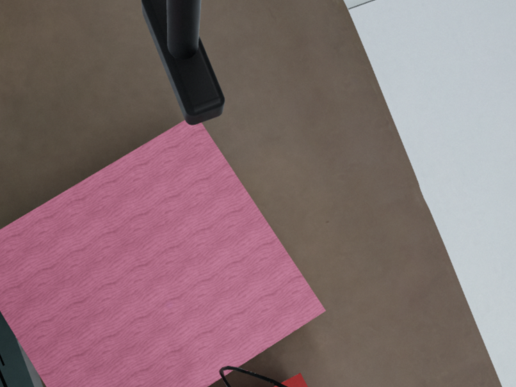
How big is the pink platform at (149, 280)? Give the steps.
Real span ≈ 48.2 cm
Edge pixels: (27, 356), (261, 212)
Span in the image = √((261 − 27)² + (356 − 212)²) = 275 px
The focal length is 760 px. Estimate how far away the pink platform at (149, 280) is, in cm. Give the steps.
Distance = focal length × real span / span in the image = 760 × 48.2 / 275 = 133.2 cm
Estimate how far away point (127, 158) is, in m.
1.37
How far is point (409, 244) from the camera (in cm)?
146.8
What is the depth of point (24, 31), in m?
1.50
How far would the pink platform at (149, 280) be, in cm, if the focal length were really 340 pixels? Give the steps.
Distance = focal length × real span / span in the image = 340 × 48.2 / 275 = 59.6 cm
